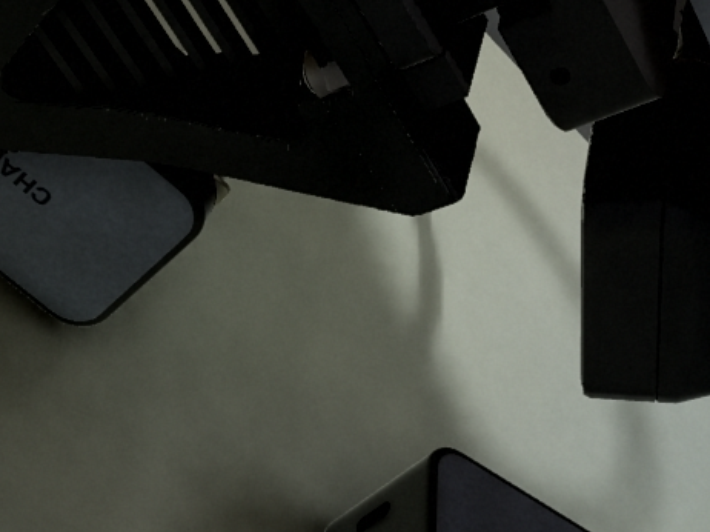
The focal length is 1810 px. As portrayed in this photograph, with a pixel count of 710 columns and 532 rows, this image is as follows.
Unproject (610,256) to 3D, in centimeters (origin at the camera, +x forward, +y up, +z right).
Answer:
(26.1, 0.1, 3.7)

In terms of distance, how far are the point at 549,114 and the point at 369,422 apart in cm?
14.0

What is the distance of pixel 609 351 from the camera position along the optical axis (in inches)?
10.70

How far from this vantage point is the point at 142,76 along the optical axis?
24.7 cm

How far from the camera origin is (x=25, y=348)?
302 mm

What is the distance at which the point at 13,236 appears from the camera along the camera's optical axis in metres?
0.300

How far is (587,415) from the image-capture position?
1.347 ft

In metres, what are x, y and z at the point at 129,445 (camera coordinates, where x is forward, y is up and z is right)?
(0.306, -0.030, -0.038)

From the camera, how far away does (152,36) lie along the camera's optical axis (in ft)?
0.795

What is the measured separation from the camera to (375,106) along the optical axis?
0.223 m

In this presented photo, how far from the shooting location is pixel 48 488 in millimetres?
288

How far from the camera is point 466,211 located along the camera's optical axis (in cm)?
42.4

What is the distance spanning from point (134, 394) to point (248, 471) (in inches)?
1.01

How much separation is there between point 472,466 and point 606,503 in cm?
8.8

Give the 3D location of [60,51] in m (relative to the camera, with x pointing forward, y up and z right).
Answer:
(0.248, 0.029, -0.040)
